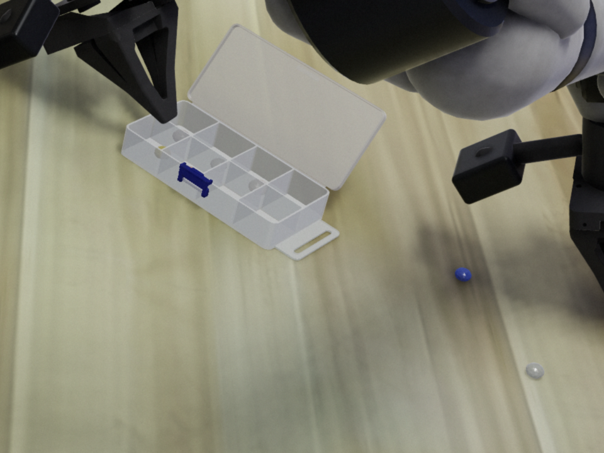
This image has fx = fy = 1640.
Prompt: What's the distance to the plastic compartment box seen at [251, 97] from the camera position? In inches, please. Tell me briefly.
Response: 44.8 in, roughly.

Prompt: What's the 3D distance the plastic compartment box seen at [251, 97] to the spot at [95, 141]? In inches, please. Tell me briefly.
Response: 4.4 in

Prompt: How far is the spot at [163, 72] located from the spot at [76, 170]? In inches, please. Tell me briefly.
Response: Close to 3.7 in.

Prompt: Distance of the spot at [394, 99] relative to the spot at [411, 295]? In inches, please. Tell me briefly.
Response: ~9.7 in

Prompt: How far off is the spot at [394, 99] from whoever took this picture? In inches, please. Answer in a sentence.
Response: That's 49.7 in.

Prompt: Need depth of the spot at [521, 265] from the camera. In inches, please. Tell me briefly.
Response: About 44.1 in from the camera.

